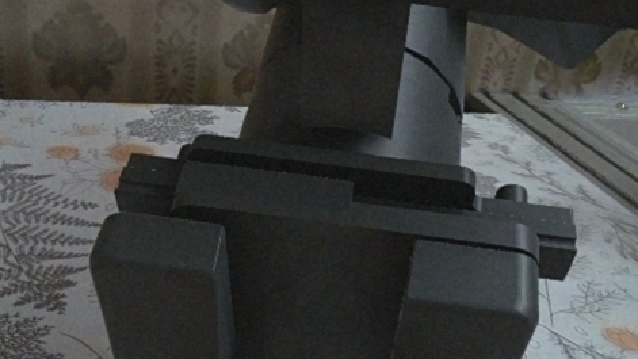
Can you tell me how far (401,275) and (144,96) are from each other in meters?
0.532

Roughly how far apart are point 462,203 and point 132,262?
5.7 cm

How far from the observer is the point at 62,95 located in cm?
62.0

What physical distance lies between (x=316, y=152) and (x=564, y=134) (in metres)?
0.540

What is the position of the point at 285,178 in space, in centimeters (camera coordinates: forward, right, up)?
(13.4, -0.6, 0.0)

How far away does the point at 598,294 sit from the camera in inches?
15.77

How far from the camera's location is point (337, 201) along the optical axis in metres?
0.131

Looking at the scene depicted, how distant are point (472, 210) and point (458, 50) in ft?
0.284

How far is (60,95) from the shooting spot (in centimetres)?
61.9

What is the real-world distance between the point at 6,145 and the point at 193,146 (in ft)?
1.241

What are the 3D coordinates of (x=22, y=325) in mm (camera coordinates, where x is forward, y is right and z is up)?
(316, -120, -59)

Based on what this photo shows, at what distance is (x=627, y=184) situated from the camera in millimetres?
554

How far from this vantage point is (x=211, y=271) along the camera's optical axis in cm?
12.1

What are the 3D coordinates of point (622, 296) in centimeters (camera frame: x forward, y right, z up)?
(40.2, 15.6, -6.0)

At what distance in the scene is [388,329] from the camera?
147mm

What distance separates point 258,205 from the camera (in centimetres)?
12.8

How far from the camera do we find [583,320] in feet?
1.231
